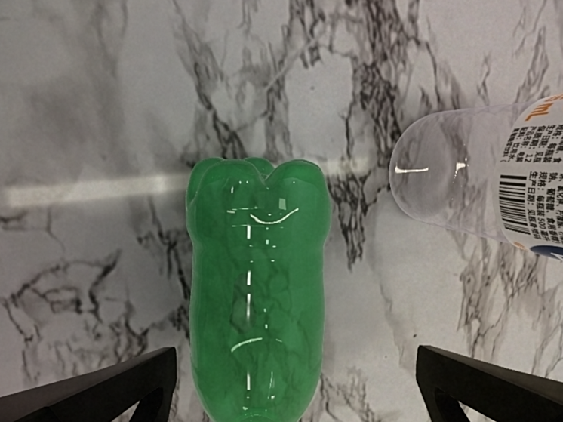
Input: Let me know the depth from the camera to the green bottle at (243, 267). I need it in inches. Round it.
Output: Approximately 4 inches.
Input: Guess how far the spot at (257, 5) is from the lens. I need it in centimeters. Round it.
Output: Approximately 15 centimeters.
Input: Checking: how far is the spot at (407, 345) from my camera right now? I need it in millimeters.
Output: Approximately 226 millimeters.
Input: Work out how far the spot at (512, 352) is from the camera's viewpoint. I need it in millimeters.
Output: Approximately 274 millimeters.
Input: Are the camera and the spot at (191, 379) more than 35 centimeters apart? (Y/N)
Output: N.
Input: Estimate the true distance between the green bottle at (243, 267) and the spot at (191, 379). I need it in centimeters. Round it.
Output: Approximately 10 centimeters.
